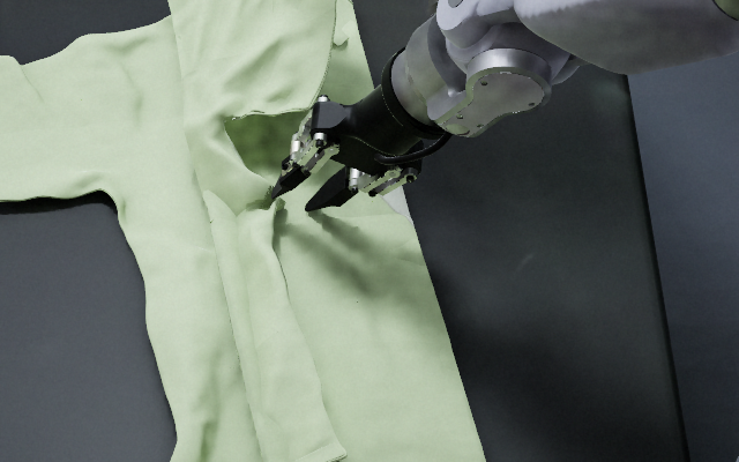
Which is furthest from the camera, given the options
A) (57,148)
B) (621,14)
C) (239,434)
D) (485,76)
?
(57,148)

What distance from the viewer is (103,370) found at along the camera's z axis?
78.98 inches

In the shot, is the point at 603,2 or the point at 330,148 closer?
the point at 603,2

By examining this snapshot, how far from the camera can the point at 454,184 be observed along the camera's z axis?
2177 mm

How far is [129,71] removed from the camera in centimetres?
224.9

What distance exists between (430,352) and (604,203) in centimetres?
23.2

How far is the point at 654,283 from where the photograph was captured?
210.1 cm

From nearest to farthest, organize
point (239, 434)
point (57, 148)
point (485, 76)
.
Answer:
1. point (485, 76)
2. point (239, 434)
3. point (57, 148)

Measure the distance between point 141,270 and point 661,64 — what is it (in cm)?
48.9

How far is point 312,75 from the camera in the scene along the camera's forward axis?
7.008 feet

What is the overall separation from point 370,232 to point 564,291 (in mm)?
154

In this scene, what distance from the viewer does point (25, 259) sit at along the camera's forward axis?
6.858 ft

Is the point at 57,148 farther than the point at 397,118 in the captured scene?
Yes

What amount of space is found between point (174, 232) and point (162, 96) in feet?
0.529

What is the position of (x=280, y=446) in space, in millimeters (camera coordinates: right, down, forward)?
(-62, 149, 1926)

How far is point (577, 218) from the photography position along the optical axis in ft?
7.061

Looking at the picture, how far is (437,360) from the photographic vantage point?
6.599 ft

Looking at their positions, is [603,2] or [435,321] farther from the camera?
[435,321]

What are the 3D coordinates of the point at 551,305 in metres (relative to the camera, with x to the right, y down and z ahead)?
(0.136, 0.056, 2.078)

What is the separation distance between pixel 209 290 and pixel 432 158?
0.243 meters

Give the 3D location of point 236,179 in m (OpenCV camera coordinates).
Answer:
(-0.101, -0.039, 2.107)

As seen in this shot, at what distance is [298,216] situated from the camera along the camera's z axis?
2.119 metres

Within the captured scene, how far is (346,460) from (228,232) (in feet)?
0.816
